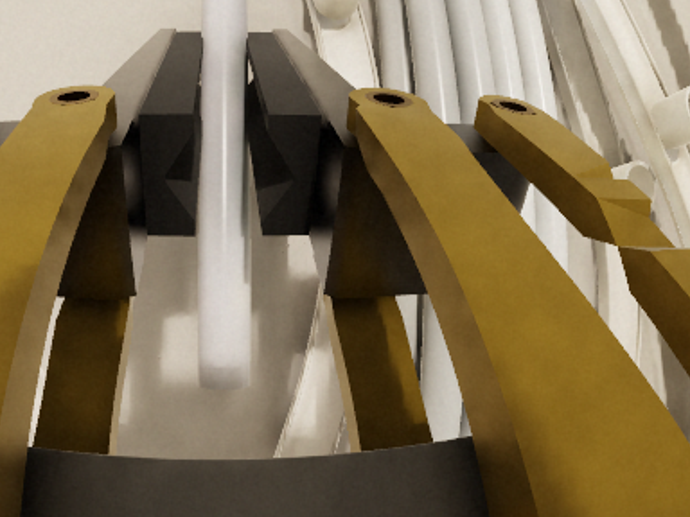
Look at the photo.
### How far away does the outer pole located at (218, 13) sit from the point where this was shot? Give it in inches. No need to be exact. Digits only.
4

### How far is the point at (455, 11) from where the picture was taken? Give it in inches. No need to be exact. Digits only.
5

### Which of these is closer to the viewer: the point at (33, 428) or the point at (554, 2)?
point at (33, 428)

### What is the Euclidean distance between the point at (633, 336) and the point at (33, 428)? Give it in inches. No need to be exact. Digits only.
8

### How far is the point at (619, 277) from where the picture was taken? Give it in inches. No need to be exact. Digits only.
6

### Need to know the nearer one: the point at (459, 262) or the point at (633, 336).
point at (459, 262)

